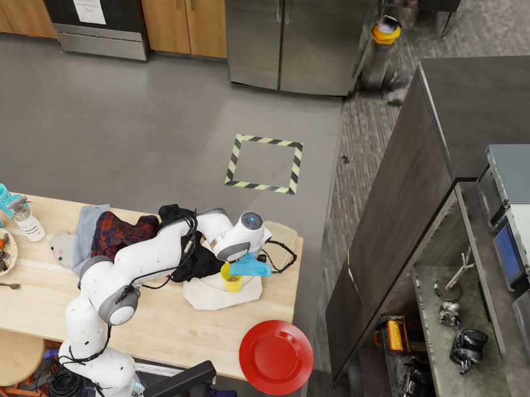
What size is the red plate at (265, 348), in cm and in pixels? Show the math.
Real span ≈ 26.1 cm
Opposite edges: (276, 320), (276, 395)
Apparent span = 395 - 320 = 75 px
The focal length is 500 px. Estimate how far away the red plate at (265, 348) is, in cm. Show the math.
Distance = focal length · real span / apparent span = 500 · 26.1 / 75 = 174.0 cm
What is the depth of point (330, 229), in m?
3.16
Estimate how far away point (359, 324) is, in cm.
202.5
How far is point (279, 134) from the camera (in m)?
3.62
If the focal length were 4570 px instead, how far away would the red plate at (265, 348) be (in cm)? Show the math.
Distance = focal length · real span / apparent span = 4570 · 26.1 / 75 = 1590.4 cm
